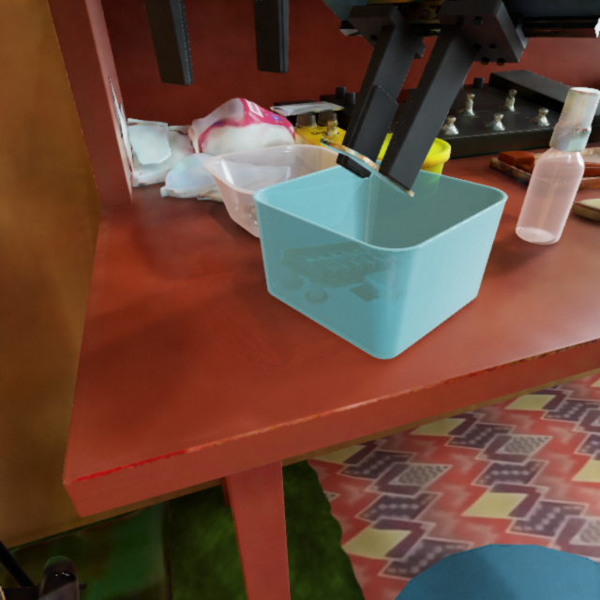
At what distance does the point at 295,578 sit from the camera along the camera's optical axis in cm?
93.3

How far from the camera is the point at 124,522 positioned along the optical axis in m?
1.051

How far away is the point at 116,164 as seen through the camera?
1.281ft

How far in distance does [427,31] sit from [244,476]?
34.8 cm

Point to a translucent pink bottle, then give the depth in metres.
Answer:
(558, 171), 0.294 metres

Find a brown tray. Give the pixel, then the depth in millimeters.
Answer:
(504, 170), 459 millimeters

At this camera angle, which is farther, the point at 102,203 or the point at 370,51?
the point at 370,51

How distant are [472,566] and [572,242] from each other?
0.567 metres

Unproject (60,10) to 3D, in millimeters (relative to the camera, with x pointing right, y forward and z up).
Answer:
(-178, 329, 215)

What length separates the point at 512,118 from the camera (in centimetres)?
56.0

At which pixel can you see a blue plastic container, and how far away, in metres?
(332,273), 0.211 metres

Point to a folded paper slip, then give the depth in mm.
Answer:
(322, 108), 549 mm

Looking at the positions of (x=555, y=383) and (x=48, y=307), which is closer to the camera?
(x=48, y=307)

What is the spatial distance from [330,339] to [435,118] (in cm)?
12.1

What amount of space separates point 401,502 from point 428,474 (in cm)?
11.5

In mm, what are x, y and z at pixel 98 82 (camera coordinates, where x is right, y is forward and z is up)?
(-163, 358, 176)

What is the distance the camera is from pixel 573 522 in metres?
1.020

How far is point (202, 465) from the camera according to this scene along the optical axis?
184 mm

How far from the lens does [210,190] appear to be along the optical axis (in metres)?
0.416

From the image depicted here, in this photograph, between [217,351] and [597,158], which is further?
[597,158]

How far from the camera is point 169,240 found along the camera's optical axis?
34.2cm
